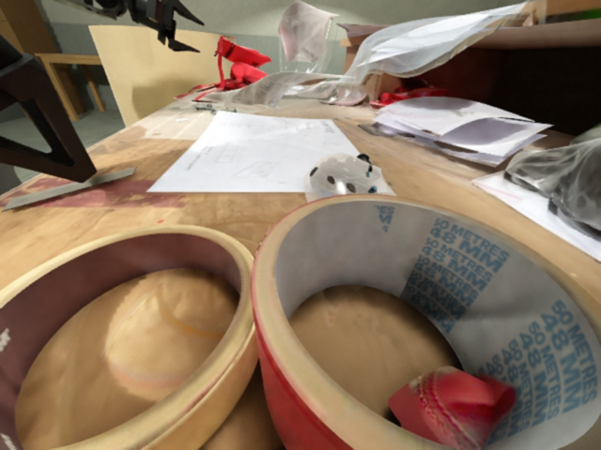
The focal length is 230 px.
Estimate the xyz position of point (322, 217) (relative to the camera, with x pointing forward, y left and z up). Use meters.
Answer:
(0.092, -0.009, 0.003)

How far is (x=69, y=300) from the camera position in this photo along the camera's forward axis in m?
0.101

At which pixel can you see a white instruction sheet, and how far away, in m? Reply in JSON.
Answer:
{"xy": [273, 165], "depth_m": 0.254}

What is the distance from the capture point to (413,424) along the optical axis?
2.79 inches

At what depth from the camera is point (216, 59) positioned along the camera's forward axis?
1177 mm

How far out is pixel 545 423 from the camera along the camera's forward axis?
0.164 feet

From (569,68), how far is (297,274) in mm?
703

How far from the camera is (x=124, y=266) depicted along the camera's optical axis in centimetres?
11.6

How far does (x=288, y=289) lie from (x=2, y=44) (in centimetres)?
19.1

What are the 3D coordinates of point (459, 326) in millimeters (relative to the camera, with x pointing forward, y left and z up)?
(95, -65, -42)

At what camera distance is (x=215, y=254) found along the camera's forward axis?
0.116 metres

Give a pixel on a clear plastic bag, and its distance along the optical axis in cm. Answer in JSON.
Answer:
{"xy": [403, 49], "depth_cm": 29.8}

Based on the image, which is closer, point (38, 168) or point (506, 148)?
point (38, 168)

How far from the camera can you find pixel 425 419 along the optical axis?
0.070 meters

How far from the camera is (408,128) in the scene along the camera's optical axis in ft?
1.211

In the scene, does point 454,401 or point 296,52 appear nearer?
point 454,401

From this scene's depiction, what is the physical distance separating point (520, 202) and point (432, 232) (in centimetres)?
18.1

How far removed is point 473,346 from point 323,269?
6.5 cm

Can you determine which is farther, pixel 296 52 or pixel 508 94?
pixel 296 52
